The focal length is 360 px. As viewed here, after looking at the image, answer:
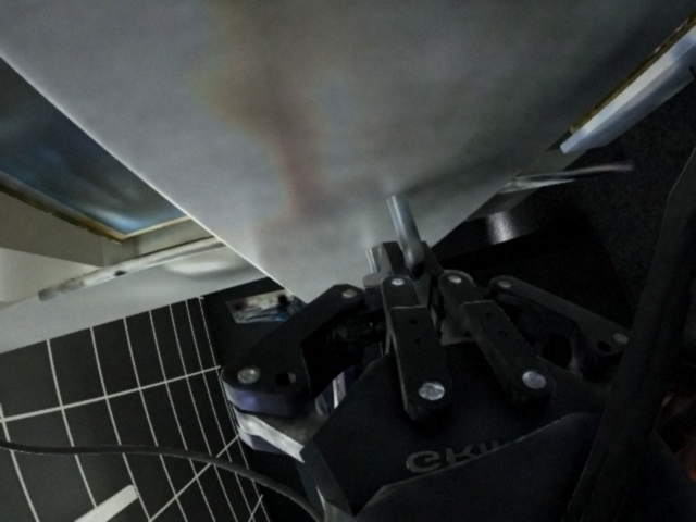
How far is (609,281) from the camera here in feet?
2.638

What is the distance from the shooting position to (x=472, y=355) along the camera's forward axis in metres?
0.094

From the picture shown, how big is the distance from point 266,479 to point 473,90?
158 mm

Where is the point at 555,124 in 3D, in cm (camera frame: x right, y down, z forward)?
(7.4, -4.9, 10.7)

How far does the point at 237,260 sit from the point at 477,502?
3.173 ft

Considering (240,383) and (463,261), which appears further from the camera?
(463,261)

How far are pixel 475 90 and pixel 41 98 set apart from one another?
40.0cm

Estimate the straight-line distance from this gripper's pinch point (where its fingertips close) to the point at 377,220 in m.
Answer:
0.022

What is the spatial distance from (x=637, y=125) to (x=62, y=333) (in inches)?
81.89

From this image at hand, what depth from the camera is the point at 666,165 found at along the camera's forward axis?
567mm

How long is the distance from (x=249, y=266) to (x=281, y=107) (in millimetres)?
1038

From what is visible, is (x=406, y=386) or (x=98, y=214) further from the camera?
(x=98, y=214)

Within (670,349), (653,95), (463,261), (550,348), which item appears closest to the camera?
(670,349)

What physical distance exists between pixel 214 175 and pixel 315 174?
3.0 centimetres

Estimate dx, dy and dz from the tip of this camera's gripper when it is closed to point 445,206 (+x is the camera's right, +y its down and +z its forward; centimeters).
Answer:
(2.5, -2.8, 1.1)

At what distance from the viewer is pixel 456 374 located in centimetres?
8.7

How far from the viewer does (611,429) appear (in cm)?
2.9

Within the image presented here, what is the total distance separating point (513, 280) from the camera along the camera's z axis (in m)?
0.126

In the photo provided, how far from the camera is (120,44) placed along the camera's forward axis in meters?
0.036

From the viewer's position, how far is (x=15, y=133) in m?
0.265

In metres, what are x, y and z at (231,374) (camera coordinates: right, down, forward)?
(-0.030, 0.029, 0.085)

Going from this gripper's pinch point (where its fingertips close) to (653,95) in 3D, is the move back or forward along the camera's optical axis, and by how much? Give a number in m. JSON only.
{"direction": "forward", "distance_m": 0.231}

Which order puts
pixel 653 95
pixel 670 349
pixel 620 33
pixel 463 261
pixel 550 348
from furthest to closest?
pixel 463 261 > pixel 653 95 > pixel 550 348 > pixel 620 33 > pixel 670 349

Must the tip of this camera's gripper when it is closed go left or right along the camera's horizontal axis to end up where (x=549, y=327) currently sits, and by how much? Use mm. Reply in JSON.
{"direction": "right", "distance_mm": 43}

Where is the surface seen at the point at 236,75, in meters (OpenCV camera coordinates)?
(-0.018, -0.030, 0.052)

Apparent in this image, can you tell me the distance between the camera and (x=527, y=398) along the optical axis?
2.81 inches
